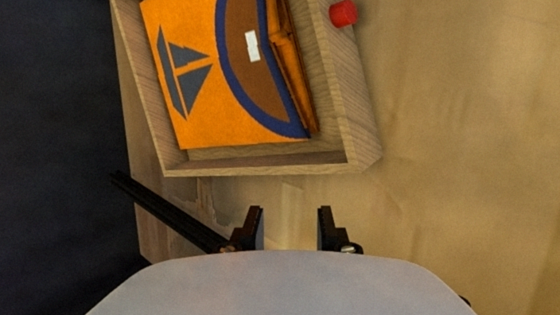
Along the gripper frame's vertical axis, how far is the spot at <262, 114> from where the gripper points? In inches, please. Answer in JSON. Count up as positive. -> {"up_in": 1.9}
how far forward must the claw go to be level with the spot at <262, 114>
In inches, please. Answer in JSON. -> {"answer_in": 5.3}
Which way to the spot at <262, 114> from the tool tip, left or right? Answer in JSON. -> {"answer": "left"}
